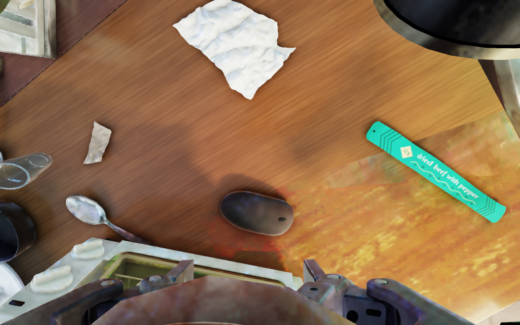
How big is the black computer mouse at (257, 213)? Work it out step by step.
True span ≈ 11.8 cm
Edges: (220, 204), (292, 222)
Span in pixels = sqrt((292 - 220)^2 + (222 - 204)^2) = 74 px
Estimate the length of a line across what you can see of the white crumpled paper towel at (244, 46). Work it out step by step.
True span ≈ 13.8 cm
Edges: (205, 4), (272, 75)
Span in pixels = sqrt((272 - 205)^2 + (75 - 4)^2) = 98 px
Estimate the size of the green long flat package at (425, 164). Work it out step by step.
True span ≈ 25.9 cm
Edges: (370, 127), (502, 215)
Span in pixels = sqrt((502 - 370)^2 + (215 - 127)^2) = 159 px
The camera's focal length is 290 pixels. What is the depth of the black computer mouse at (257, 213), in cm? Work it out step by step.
Depth = focal length * true span / span in pixels = 290 * 11.8 / 74 = 46.2 cm
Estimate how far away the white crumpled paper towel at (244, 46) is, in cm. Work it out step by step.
Depth = focal length * true span / span in pixels = 290 * 13.8 / 98 = 40.8 cm
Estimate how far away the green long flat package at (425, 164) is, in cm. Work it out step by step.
Depth = focal length * true span / span in pixels = 290 * 25.9 / 159 = 47.2 cm
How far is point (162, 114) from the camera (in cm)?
45.5
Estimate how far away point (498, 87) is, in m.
0.49
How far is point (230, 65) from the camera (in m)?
0.42
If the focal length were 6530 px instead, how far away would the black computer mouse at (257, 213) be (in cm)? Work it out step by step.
Depth = focal length * true span / span in pixels = 6530 * 11.8 / 74 = 1041.3 cm
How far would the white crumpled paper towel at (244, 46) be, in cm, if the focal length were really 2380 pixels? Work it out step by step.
Depth = focal length * true span / span in pixels = 2380 * 13.8 / 98 = 335.1 cm
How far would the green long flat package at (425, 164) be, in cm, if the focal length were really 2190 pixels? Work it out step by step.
Depth = focal length * true span / span in pixels = 2190 * 25.9 / 159 = 356.7 cm
